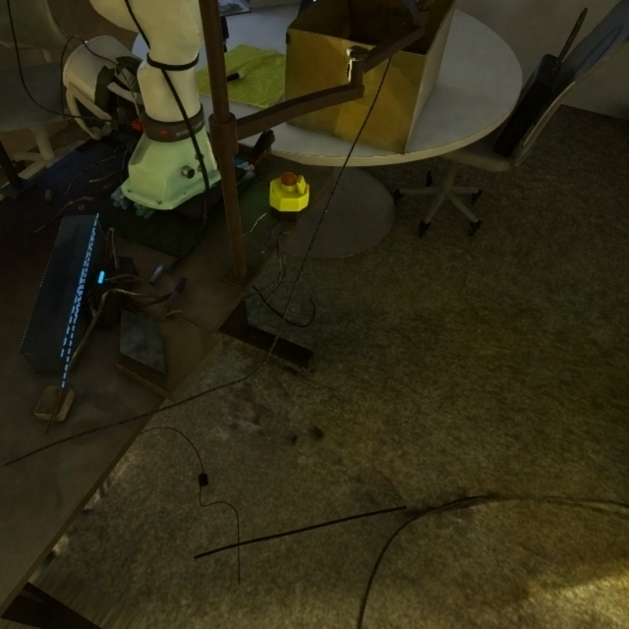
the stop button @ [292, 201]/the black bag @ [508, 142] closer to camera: the stop button
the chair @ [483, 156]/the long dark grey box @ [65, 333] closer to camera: the long dark grey box
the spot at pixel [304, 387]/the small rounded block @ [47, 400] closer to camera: the small rounded block @ [47, 400]
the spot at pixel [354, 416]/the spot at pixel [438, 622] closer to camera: the spot at pixel [438, 622]
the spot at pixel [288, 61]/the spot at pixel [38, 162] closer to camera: the spot at pixel [288, 61]
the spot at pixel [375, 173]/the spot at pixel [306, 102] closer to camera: the spot at pixel [306, 102]
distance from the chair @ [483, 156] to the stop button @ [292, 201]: 1.1 m
